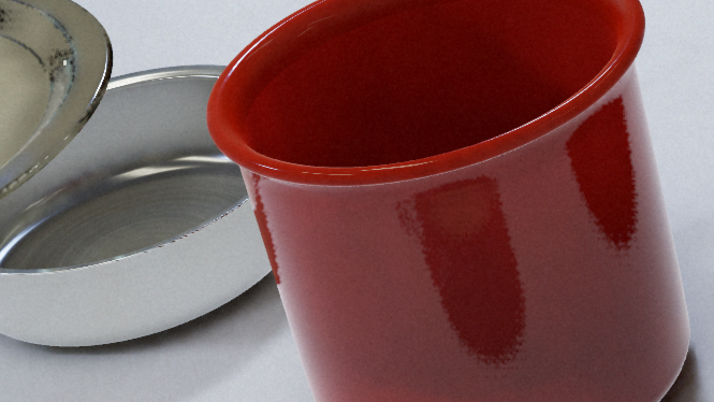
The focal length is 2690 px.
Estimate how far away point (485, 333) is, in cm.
53.5
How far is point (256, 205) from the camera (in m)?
0.55
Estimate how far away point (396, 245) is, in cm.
52.7
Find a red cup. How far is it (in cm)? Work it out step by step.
Pixel: (422, 102)
Endpoints: (268, 258), (658, 170)
Apparent span = √((658 − 268)² + (258 − 170)²) = 400 px
Real span ≈ 8.1 cm
Depth = focal length × real span ÷ apparent span = 2690 × 8.1 ÷ 400 = 54.5 cm
